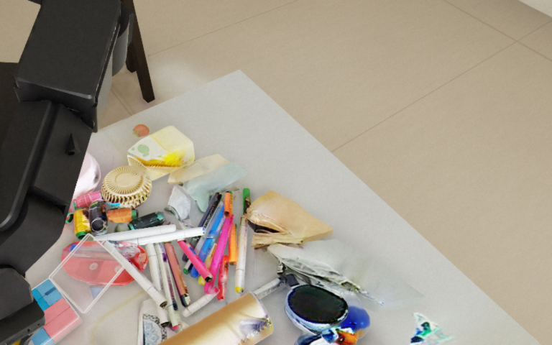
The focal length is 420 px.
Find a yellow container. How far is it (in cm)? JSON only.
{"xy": [169, 148], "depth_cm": 74.6}
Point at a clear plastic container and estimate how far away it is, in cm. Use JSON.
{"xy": [77, 272], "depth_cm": 63.0}
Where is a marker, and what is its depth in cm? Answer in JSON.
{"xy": [159, 248], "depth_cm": 67.7}
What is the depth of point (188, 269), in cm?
66.0
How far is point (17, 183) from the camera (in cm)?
42.4
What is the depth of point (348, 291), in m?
0.614
